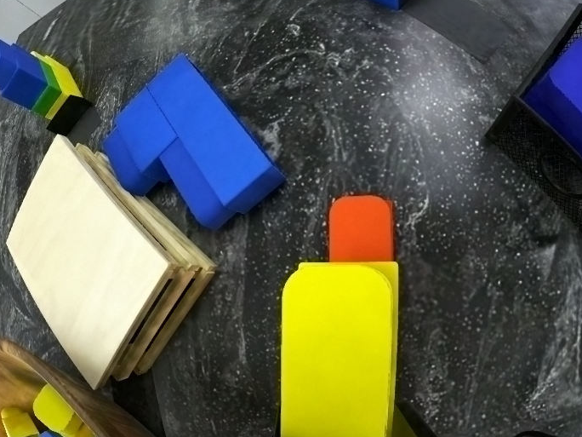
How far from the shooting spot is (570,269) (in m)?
0.166

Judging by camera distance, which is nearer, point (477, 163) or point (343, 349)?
point (343, 349)

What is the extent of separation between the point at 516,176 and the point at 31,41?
2.143ft

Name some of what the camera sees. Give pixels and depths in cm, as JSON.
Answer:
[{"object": "short blue brick", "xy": [130, 140], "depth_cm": 23.0}, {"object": "yellow toy brick", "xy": [339, 371], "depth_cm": 7.8}, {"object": "blue toy brick", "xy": [229, 181], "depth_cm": 20.1}]

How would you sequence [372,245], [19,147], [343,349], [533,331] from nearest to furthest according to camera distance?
1. [343,349]
2. [372,245]
3. [533,331]
4. [19,147]

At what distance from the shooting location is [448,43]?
209 mm

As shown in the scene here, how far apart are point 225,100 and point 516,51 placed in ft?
0.757

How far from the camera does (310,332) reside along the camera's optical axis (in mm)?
82

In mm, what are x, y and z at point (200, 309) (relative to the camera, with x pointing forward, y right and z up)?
(229, -65, -65)

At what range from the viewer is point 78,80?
1.024ft

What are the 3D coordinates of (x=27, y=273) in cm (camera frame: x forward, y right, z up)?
(21.0, -20.9, -4.3)

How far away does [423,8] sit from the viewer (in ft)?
0.715

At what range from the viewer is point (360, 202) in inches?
5.99

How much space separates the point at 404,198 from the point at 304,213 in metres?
0.065

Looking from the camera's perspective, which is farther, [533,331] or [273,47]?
[273,47]

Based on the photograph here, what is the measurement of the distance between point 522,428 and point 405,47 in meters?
0.282

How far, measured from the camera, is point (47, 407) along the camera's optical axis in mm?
149

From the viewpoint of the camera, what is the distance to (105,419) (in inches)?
6.01
